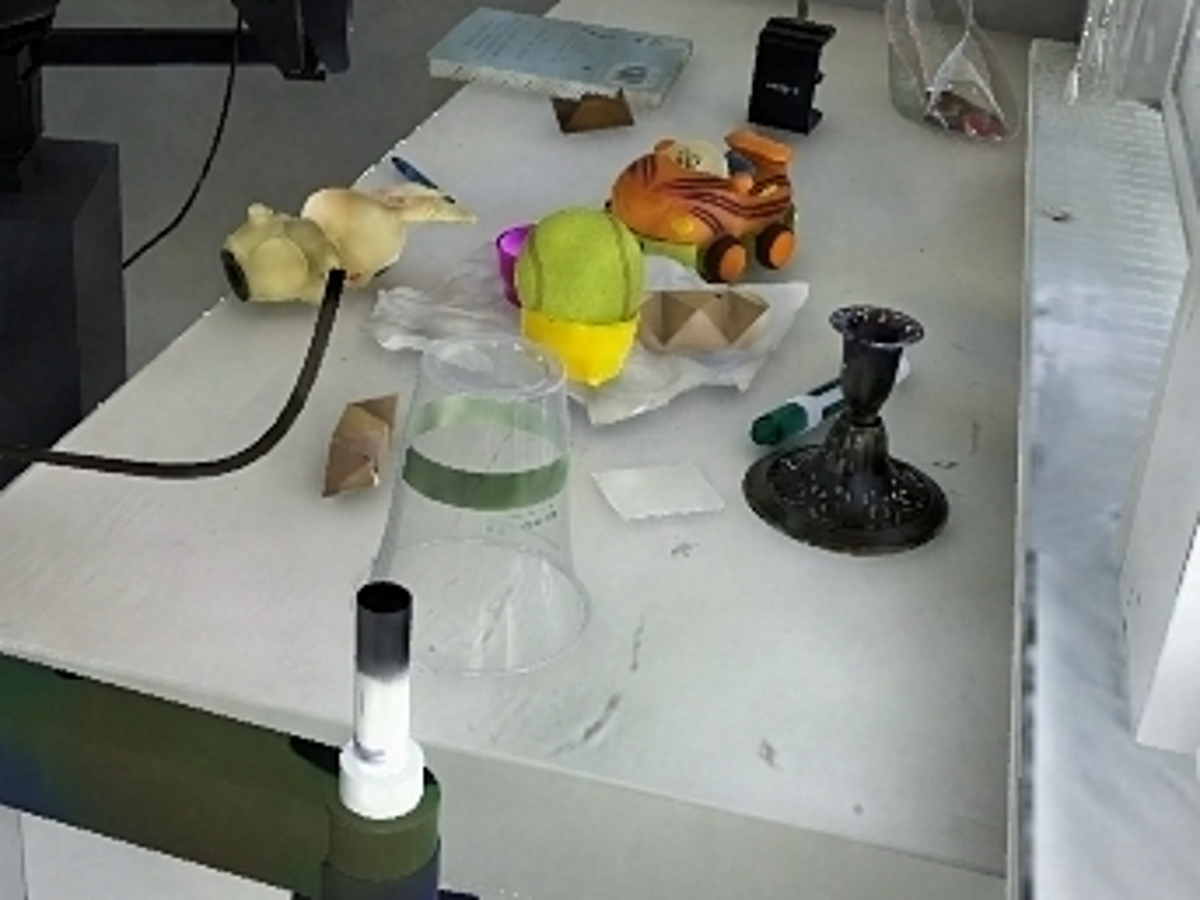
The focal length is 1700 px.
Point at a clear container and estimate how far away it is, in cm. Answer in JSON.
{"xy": [512, 604], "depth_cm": 63.6}
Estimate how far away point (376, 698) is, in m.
0.332
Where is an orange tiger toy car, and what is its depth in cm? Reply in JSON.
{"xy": [704, 229], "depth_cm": 97.1}
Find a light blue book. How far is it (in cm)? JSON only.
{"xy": [589, 50], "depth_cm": 133.2}
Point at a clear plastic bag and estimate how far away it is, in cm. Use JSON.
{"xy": [981, 89], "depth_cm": 128.2}
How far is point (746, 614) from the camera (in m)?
0.693
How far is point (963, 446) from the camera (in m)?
0.843
